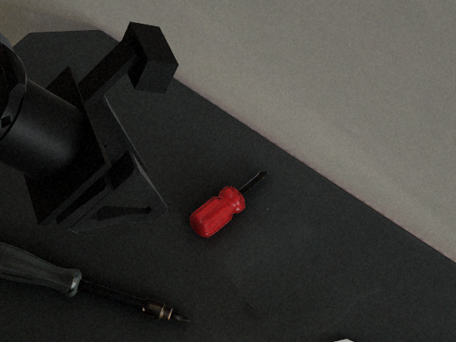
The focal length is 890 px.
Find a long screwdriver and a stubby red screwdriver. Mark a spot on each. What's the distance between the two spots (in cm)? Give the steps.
Long screwdriver: pixel (71, 280), depth: about 70.0 cm
Stubby red screwdriver: pixel (230, 203), depth: about 74.9 cm
Gap across the image: about 14.1 cm
Depth gap = 74.9 - 70.0 = 4.9 cm
Straight-line distance = sqrt(gap across the image^2 + depth gap^2) = sqrt(14.1^2 + 4.9^2) = 14.9 cm
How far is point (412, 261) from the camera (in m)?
0.753
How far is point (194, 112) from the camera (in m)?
0.818
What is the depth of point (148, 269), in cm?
73.2
